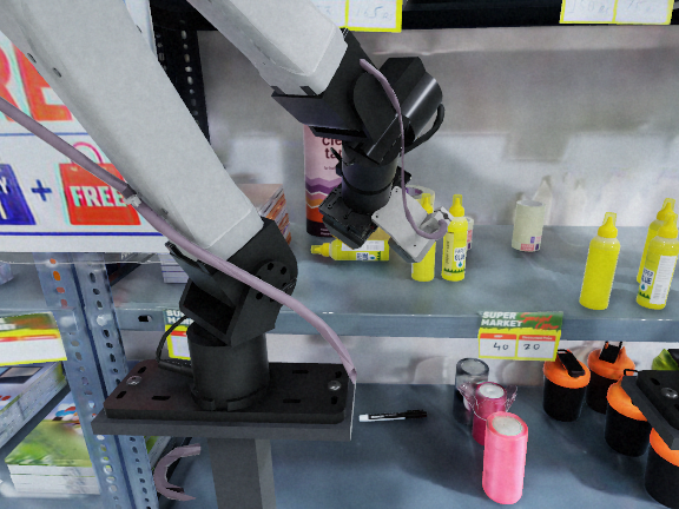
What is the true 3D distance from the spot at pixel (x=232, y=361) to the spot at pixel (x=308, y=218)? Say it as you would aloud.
four hundred ninety-seven millimetres
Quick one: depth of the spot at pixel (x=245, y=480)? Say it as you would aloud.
four hundred ten millimetres
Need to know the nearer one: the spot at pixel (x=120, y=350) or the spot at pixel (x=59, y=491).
the spot at pixel (x=120, y=350)
